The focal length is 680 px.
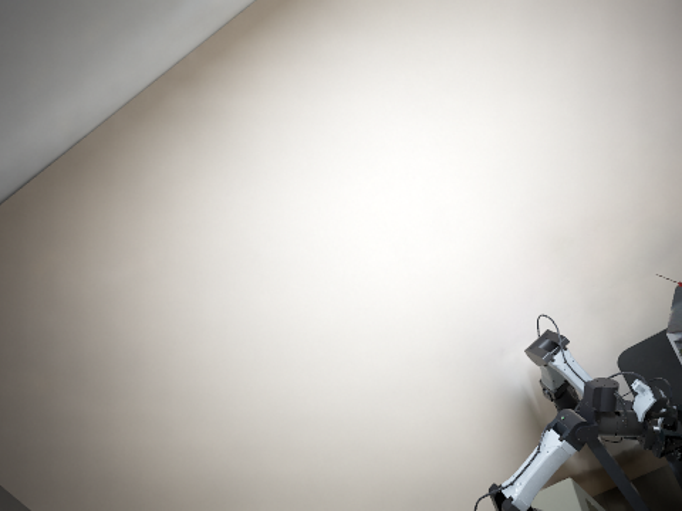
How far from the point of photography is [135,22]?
64.3cm

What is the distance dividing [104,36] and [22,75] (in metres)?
0.119

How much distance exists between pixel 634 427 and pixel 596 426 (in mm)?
95

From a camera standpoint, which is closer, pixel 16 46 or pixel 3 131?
pixel 16 46

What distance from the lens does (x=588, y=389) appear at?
1.484 metres

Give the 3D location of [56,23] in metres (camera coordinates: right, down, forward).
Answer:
(-0.171, -0.140, 0.412)

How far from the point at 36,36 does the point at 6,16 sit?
8.6cm

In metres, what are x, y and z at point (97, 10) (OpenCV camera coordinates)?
(-0.165, -0.167, 0.465)

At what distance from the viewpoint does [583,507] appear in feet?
7.204

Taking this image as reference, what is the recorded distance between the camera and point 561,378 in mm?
2063

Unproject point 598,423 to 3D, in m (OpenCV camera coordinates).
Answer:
(0.574, 0.375, 1.487)

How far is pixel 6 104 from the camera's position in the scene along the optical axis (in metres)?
0.552

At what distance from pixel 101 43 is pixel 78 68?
2.41 inches

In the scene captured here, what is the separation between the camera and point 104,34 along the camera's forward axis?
58.1 centimetres

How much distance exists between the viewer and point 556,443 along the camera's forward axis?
1466 mm

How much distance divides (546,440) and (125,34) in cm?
123.2

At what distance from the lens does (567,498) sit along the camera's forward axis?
222.7cm

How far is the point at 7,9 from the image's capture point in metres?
0.315

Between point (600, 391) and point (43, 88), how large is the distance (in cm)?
128.0
